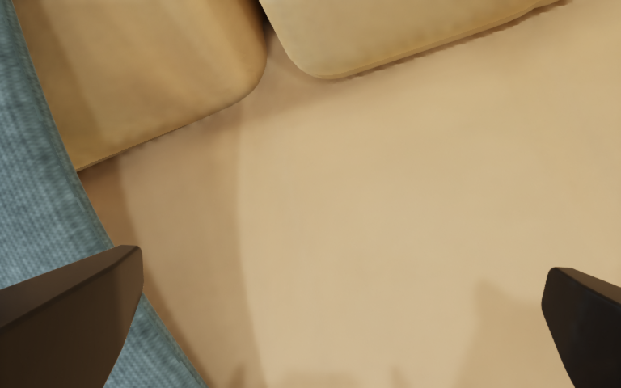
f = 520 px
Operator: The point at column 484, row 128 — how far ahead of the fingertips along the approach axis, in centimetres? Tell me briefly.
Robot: 26.1 cm along the approach axis.
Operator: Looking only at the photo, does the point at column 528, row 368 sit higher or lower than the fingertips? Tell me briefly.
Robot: In the photo, the point at column 528, row 368 appears lower than the fingertips.
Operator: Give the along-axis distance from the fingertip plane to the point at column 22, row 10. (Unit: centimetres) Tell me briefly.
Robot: Something like 27.7 cm.
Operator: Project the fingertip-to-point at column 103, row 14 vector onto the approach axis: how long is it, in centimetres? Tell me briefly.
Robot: Roughly 29.0 cm.
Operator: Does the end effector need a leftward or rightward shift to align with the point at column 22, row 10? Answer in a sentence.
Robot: It's left for the point at column 22, row 10.
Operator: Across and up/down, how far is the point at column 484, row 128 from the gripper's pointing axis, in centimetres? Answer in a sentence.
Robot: Shift 11.5 cm to the right and 2.5 cm down.
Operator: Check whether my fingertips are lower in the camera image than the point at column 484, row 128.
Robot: Yes.
